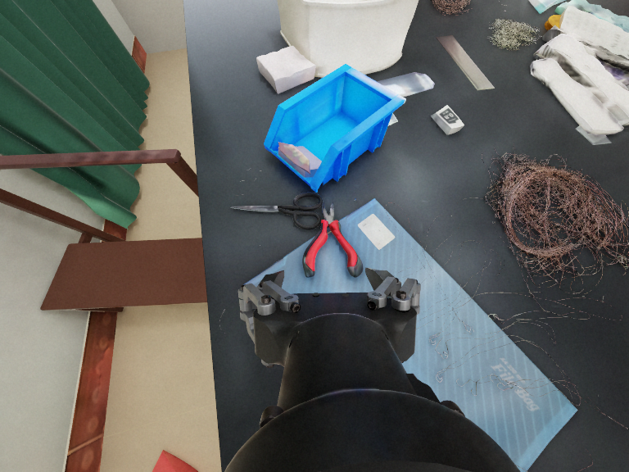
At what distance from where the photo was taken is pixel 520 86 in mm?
434

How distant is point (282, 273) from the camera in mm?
217

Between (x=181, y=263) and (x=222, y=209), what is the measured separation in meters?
0.586

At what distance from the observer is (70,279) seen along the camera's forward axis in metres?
0.750

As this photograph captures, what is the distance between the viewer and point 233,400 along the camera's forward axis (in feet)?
0.758

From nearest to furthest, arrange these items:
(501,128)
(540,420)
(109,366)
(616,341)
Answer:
1. (540,420)
2. (616,341)
3. (501,128)
4. (109,366)

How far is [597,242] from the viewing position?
0.982ft

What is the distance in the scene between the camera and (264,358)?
11.0 centimetres

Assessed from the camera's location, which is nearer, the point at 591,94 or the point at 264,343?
the point at 264,343

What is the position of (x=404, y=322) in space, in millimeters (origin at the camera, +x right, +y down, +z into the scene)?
(46, 45, 105)

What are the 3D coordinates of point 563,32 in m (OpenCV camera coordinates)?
(0.569, -0.465, 0.466)

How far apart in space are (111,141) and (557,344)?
174.0 centimetres

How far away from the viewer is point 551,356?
245 millimetres

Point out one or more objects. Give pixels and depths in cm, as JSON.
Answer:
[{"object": "chair", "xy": [114, 272], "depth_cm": 75.8}, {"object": "blue plastic crate", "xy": [347, 124], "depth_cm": 38.9}, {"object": "long white packet", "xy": [595, 73], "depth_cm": 40.9}, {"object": "red handled pliers", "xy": [307, 261], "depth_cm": 27.5}]

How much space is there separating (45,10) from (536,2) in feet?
6.138

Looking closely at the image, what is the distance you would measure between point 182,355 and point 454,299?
1104mm

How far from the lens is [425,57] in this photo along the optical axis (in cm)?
47.5
